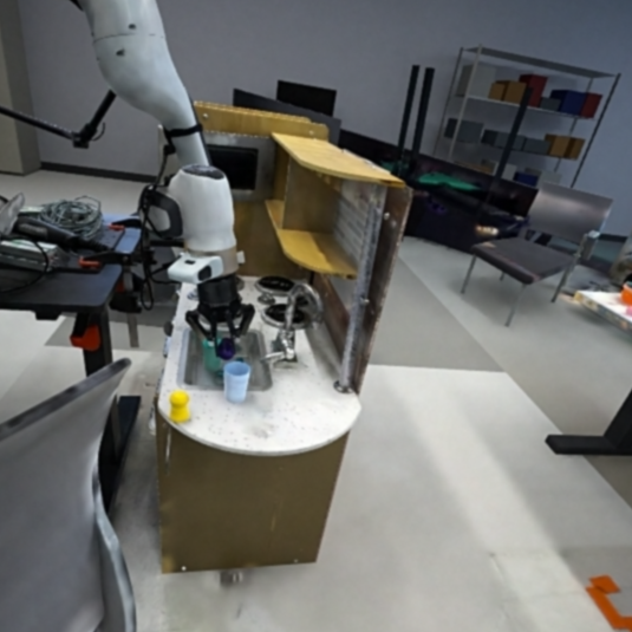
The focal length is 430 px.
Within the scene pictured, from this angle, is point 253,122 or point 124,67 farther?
point 253,122

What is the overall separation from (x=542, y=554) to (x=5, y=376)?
6.376 ft

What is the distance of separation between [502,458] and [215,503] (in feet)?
3.806

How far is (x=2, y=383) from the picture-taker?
1.554 metres

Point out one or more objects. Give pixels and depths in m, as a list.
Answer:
- faucet [291, 307]: 0.899 m
- blue cup [236, 369]: 0.803 m

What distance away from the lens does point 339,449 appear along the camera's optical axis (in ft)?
3.079

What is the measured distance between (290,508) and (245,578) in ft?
0.791

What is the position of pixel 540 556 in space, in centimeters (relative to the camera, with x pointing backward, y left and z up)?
(-124.9, -66.5, -71.6)

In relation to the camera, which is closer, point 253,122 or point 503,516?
point 253,122

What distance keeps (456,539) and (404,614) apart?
0.311 metres

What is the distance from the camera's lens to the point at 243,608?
98.3cm

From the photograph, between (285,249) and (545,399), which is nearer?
(285,249)

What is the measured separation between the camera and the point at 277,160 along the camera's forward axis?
122.8 centimetres

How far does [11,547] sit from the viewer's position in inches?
14.90

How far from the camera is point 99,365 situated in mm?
1070

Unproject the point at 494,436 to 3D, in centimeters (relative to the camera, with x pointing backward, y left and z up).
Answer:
(-173.6, -72.5, -49.3)

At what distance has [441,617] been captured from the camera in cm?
104.1

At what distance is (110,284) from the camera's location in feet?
2.732
